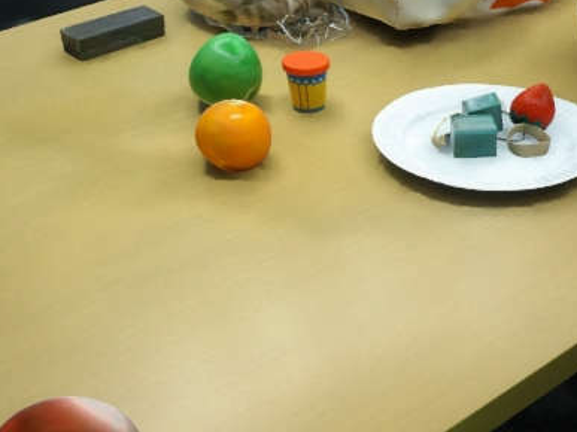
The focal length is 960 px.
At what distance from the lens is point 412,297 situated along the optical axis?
76.3 cm

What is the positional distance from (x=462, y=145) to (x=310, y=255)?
0.21 m

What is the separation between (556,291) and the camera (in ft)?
2.50

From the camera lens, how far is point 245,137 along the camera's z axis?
0.91 m

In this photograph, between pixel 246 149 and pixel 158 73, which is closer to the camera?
pixel 246 149

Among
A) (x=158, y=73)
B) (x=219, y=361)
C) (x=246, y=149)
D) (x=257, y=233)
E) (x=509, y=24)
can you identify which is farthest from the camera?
(x=509, y=24)

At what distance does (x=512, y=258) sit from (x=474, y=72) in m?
0.37

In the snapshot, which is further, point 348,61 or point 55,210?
point 348,61

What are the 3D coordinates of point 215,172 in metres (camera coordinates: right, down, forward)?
(-0.072, -0.044, 0.946)

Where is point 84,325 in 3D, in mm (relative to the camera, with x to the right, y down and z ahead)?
(-162, 87, 748)

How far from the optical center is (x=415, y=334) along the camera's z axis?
2.377ft

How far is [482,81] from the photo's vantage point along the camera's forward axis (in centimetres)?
109.3

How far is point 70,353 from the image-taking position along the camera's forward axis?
72.0 centimetres

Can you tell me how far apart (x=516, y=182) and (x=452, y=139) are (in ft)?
0.32

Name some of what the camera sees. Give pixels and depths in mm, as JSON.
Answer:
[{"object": "orange fruit", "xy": [237, 130], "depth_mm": 910}, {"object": "green fruit", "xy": [221, 58], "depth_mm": 1016}, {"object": "dark grey block", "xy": [106, 33], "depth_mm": 1200}]

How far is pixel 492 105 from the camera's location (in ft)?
3.16

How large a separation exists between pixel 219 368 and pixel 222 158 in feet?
0.91

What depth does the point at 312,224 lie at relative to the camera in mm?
859
